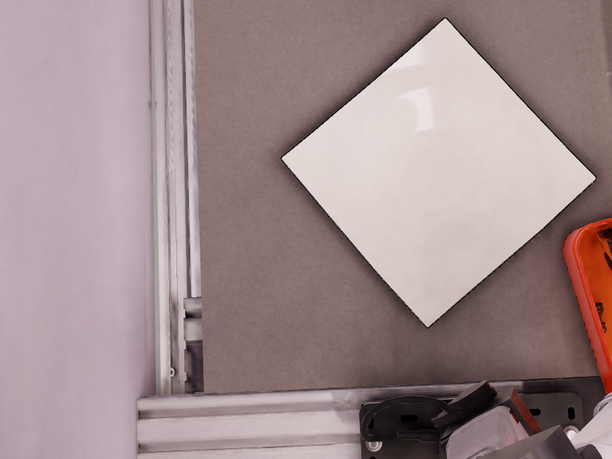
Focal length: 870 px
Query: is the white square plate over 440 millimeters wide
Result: no
